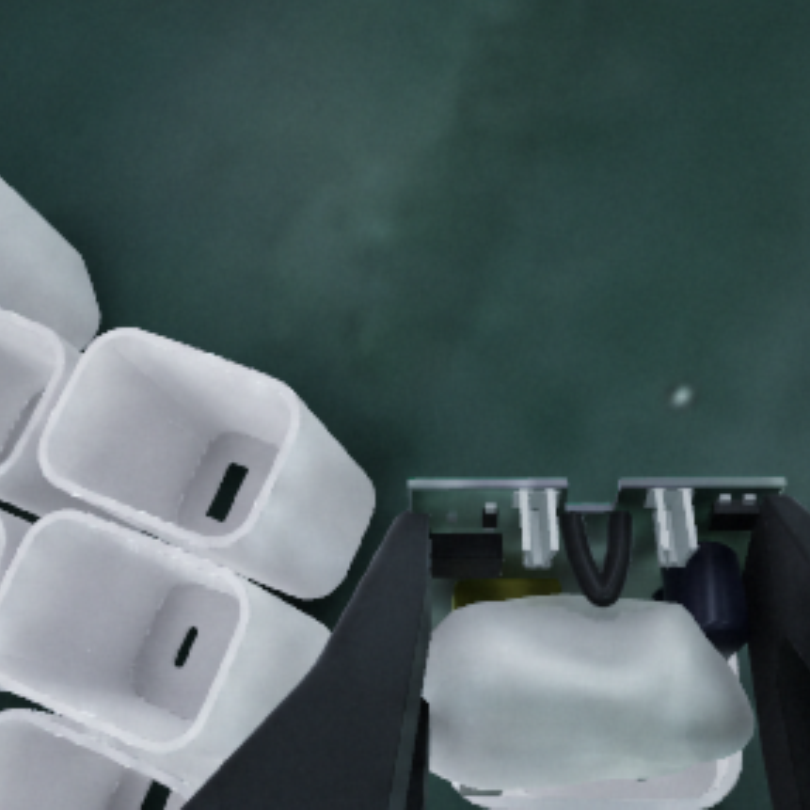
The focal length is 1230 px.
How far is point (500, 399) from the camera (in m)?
0.251
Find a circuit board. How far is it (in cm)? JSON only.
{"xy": [571, 678], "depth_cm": 11.2}
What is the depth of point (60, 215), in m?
0.286
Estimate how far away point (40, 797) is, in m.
0.213
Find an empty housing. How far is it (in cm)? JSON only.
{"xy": [114, 661], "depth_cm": 23.7}
